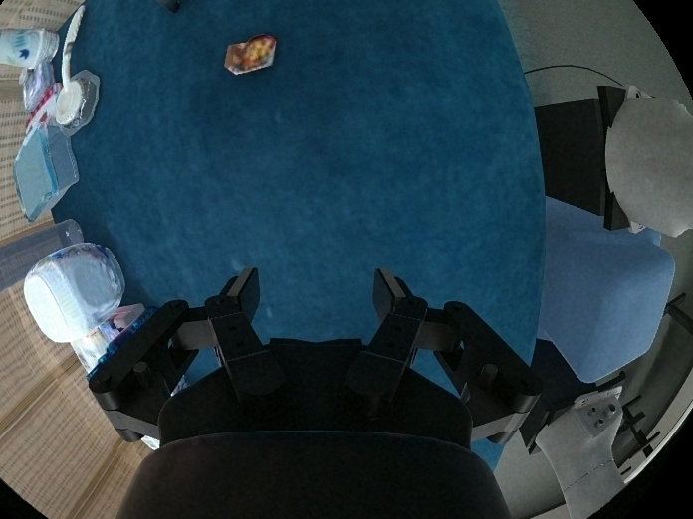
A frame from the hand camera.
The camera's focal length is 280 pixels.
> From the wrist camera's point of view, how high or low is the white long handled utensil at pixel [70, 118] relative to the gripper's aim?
Up: 15.7 cm
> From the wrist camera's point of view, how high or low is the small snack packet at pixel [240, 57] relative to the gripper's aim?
Up: 16.7 cm
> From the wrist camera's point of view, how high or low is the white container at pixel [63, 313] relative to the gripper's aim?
Down: 7.1 cm
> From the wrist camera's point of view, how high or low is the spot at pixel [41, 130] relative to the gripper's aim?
Up: 15.3 cm
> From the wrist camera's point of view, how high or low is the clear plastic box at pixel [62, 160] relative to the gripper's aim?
Up: 10.7 cm
